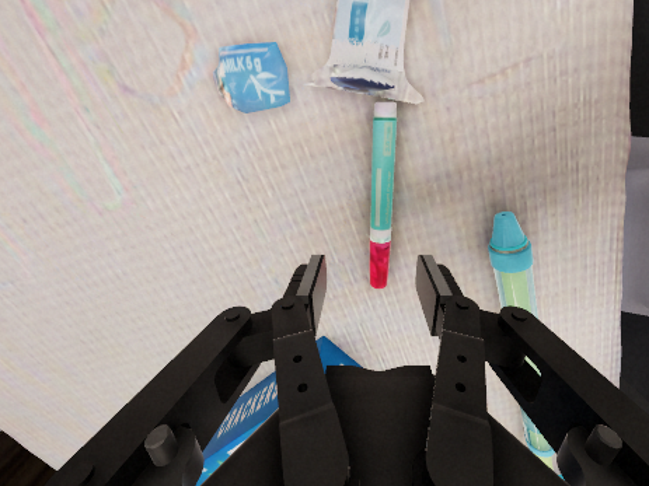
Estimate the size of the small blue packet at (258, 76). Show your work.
Real size ≈ 5.0 cm
Edge pixels: (214, 82), (287, 73)
Size in the image = sqrt((287 - 214)^2 + (82 - 73)^2) = 74 px
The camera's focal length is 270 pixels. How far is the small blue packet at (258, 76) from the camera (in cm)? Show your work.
Distance = focal length * real size / size in the image = 270 * 5.0 / 74 = 18.2 cm
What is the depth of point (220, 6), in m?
0.171
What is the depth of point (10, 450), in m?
0.569
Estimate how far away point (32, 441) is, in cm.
34.1
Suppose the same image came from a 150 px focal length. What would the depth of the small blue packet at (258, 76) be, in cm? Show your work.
Distance = focal length * real size / size in the image = 150 * 5.0 / 74 = 10.1 cm
